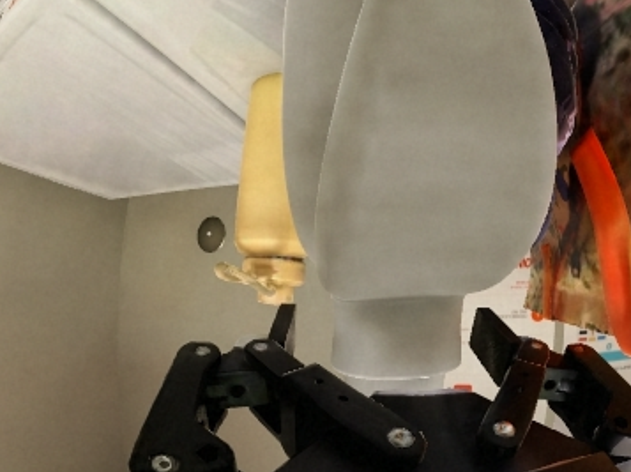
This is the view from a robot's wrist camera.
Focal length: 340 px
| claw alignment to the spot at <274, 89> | left: 87 mm / up: 155 mm |
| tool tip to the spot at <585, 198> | 217 mm |
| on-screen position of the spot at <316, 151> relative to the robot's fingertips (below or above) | above |
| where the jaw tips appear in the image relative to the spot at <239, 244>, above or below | below |
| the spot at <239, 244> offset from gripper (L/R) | left: 118 mm |
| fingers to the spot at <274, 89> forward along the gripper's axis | 231 mm |
